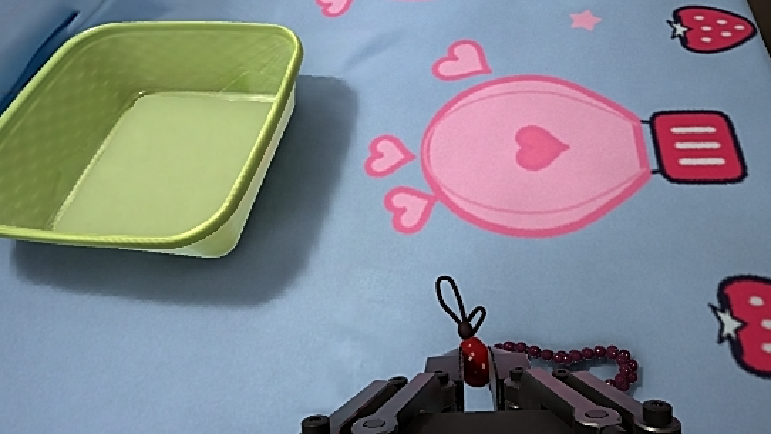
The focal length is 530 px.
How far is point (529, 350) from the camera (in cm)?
28.2
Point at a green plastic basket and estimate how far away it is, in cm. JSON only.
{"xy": [182, 181], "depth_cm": 37.2}
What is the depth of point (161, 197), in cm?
36.6
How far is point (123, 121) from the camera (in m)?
0.41
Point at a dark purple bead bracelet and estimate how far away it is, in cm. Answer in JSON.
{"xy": [629, 377], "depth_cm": 27.5}
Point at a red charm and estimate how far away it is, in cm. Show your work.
Position in the image: (465, 330)
Endpoints: (454, 281), (486, 383)
Span in the image = sqrt((486 - 454)^2 + (383 - 281)^2) = 107 px
Actual span ≈ 4.7 cm
Distance = focal length * actual span / span in the image = 530 * 4.7 / 107 = 23.3 cm
